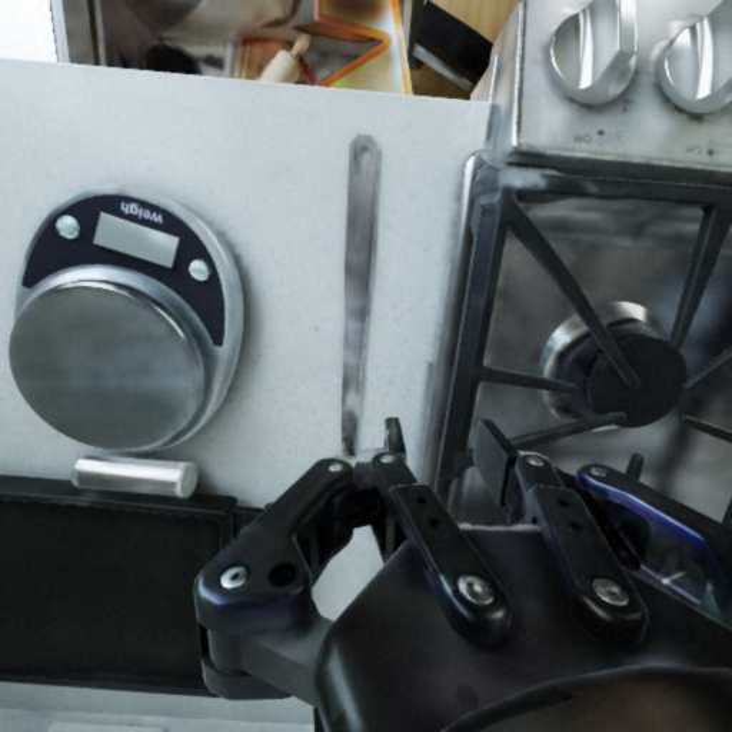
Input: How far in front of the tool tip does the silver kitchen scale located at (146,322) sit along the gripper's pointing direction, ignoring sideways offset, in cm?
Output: 8.8 cm
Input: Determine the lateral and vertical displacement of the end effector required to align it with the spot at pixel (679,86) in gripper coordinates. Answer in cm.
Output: Right by 15.5 cm and up by 18.5 cm
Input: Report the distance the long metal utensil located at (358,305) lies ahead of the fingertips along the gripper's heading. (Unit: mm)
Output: 120 mm
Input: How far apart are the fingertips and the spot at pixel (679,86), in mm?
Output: 258 mm
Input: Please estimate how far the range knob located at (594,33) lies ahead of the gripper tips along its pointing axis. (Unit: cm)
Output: 9.0 cm
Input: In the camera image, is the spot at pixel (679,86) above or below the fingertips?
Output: Above
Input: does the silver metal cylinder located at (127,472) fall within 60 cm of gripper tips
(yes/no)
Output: Yes
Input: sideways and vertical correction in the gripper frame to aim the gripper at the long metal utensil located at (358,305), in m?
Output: Left by 0.040 m and up by 0.053 m
